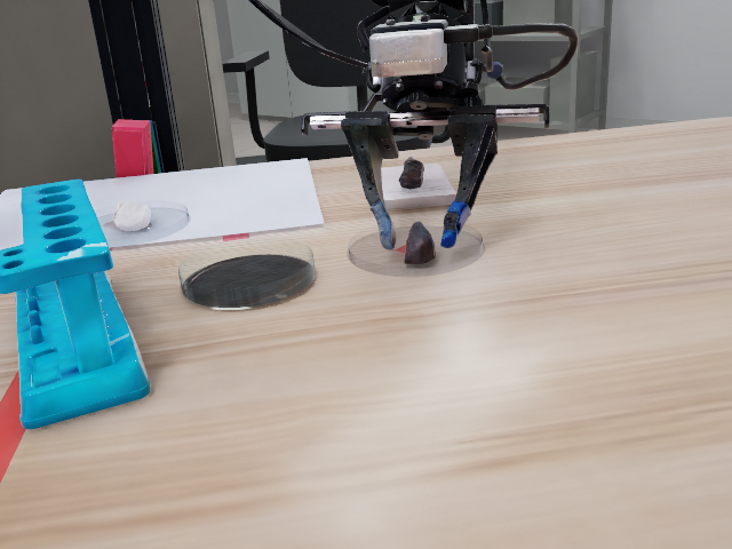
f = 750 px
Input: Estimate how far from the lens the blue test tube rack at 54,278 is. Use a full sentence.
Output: Measured from the camera, the blue test tube rack at 54,278 is 33.4 cm away.
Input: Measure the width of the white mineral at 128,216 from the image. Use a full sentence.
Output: To grasp the white mineral at 128,216, the gripper must open about 2.4 cm.
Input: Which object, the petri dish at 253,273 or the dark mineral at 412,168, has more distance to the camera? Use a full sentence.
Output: Out of the petri dish at 253,273 and the dark mineral at 412,168, the one further from the camera is the dark mineral.
